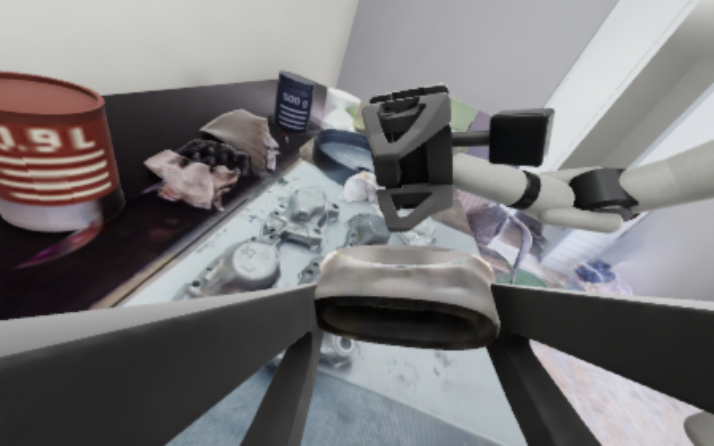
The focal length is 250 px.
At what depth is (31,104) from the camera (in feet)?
0.73

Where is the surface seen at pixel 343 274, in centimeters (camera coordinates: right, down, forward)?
(-0.3, 1.3, 6.4)

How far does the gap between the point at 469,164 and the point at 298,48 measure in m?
1.17

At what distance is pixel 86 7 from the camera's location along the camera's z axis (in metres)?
0.44

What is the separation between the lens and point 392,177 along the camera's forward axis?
8.86 inches

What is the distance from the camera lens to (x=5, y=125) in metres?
0.20

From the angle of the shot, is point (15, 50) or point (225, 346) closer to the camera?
point (225, 346)

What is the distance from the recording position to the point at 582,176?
1.223 feet

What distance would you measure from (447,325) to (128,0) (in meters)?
0.76

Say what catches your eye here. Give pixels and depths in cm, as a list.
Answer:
- crumpled rag (171,164): 34.7 cm
- dark cylindrical container (290,86): 58.6 cm
- silver metal housing (305,219): 34.0 cm
- oval ring (376,287): 5.7 cm

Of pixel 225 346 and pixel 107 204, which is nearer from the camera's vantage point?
pixel 225 346

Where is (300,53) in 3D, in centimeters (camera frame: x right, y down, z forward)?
(-26.1, -81.4, 120.1)

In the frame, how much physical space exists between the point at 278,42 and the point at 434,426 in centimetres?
123.5

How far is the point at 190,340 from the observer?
0.92 inches

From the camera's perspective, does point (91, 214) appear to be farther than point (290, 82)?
No

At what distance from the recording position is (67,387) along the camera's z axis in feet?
0.05

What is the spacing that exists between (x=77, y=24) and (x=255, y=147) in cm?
33.4

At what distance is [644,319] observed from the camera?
28 mm
